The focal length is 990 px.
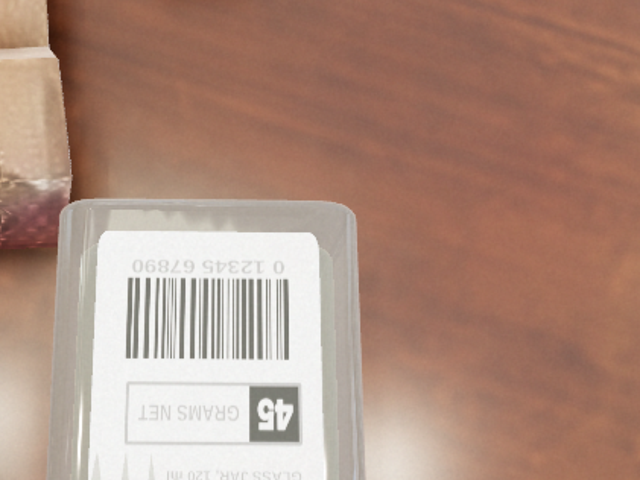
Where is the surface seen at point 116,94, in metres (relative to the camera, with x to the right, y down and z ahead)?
(-0.038, -0.027, 0.181)

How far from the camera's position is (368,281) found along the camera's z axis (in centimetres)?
17.5

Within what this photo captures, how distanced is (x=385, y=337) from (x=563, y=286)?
3.3 centimetres

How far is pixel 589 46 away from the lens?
197 mm

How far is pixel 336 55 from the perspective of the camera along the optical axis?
0.190 metres

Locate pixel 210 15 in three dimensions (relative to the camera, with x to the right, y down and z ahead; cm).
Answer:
(-2.1, -4.3, 18.9)

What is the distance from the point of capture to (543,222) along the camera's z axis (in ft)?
0.601

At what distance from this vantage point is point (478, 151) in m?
0.186

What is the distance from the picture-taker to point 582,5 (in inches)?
7.85

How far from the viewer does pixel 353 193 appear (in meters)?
0.181

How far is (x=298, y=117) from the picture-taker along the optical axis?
0.605 feet

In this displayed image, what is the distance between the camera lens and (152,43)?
0.186 meters

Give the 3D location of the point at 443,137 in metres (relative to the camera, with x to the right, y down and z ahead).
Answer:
(0.022, -0.019, 0.187)

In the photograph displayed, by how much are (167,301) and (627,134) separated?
0.103 m

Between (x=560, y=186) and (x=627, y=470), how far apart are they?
5.1 centimetres
